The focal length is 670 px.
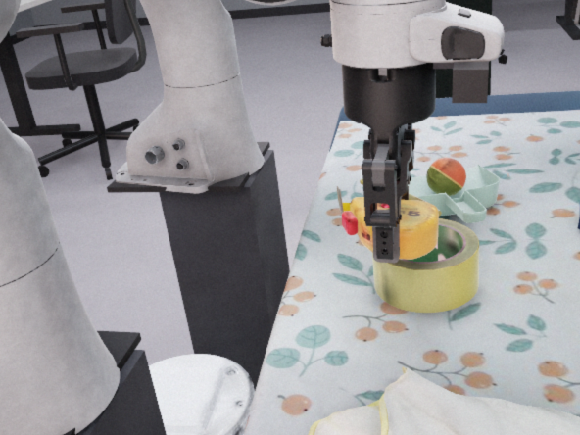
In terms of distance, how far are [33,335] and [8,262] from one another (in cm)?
6.4

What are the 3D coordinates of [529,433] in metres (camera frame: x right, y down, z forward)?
(0.164, 0.148, 0.456)

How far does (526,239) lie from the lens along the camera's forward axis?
2.379 ft

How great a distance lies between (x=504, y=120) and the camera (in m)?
1.059

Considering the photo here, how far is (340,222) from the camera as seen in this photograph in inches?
31.86

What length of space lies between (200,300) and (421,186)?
40.3cm

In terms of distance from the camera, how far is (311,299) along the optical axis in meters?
0.671

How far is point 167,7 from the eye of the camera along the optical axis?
2.761ft

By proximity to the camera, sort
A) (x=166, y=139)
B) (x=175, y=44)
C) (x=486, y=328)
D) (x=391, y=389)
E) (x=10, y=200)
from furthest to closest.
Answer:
(x=166, y=139) → (x=175, y=44) → (x=486, y=328) → (x=391, y=389) → (x=10, y=200)

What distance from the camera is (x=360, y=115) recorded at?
522 millimetres

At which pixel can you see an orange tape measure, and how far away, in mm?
(425, 227), 564 mm

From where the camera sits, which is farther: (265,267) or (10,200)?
(265,267)

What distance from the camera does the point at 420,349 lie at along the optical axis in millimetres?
583

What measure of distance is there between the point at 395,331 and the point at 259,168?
44.1 centimetres

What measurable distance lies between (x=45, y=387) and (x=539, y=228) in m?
0.531

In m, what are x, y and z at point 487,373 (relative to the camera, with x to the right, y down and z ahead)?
(0.162, 0.128, 0.545)

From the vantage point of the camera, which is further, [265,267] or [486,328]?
[265,267]

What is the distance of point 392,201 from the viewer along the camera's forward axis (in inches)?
20.18
